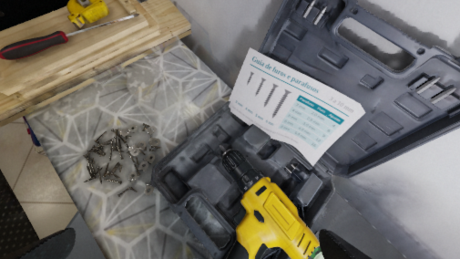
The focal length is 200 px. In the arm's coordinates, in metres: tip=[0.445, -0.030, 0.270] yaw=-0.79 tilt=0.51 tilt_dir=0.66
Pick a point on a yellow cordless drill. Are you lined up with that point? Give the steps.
Yellow cordless drill: pixel (279, 220)
Where the gripper would land: (212, 205)
Gap right in the image ≈ 0.096 m
Gap up in the image ≈ -0.018 m
Image right, in the arm's axes = (cos(yaw), sin(yaw)) = (cos(-0.79), sin(-0.79)) = (0.704, -0.710)
Image up, in the arm's axes = (-sin(yaw), cos(yaw)) = (0.710, 0.704)
Move = gap right × image right + gap up × image up = 0.096 × (0.704, -0.710) + (-0.018) × (0.710, 0.704) = (0.055, -0.081) m
Goal = tip + move = (0.445, -0.030) + (0.055, -0.081) = (0.500, -0.111) m
Length of the move = √(0.055² + (-0.081)²) = 0.098 m
Lined up (within 0.02 m)? 0.098 ≥ 0.02, so no
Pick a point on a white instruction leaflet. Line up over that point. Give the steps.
White instruction leaflet: pixel (269, 102)
Where the gripper would land: (212, 205)
Gap right in the image ≈ 0.100 m
Gap up in the image ≈ 0.171 m
Image right, in the arm's axes = (cos(yaw), sin(yaw)) = (cos(-0.79), sin(-0.79)) = (0.704, -0.710)
Image up, in the arm's axes = (-sin(yaw), cos(yaw)) = (0.710, 0.704)
Move = gap right × image right + gap up × image up = 0.100 × (0.704, -0.710) + 0.171 × (0.710, 0.704) = (0.192, 0.049) m
Goal = tip + move = (0.445, -0.030) + (0.192, 0.049) = (0.637, 0.019) m
Length of the move = √(0.192² + 0.049²) = 0.198 m
Lined up to begin with (within 0.02 m)? 0.198 ≥ 0.02, so no
